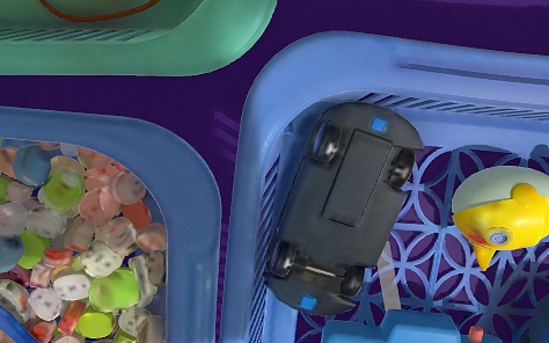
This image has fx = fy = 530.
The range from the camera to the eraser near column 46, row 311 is 17 centimetres.
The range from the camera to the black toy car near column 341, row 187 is 15 centimetres.
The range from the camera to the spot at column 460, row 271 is 18 centimetres.
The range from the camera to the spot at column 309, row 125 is 17 centimetres.
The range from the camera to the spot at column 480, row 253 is 16 centimetres.
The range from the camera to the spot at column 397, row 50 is 12 centimetres.
